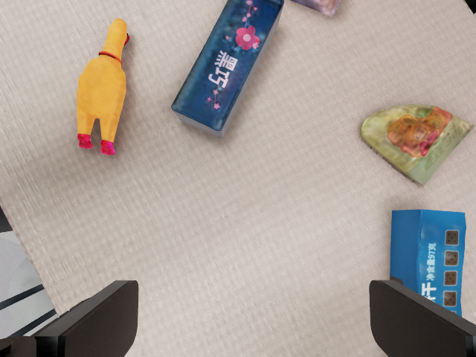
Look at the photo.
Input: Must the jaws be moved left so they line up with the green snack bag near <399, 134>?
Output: Nope.
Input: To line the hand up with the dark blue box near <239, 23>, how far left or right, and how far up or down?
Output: 0.5 centimetres left, then 21.9 centimetres up.
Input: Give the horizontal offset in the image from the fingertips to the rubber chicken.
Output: 13.9 centimetres left.
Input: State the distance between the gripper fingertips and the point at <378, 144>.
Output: 24.7 centimetres.
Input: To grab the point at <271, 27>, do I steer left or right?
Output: Right.
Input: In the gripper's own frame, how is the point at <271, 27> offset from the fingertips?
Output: 2.9 centimetres right, then 21.6 centimetres up, then 14.0 centimetres forward.
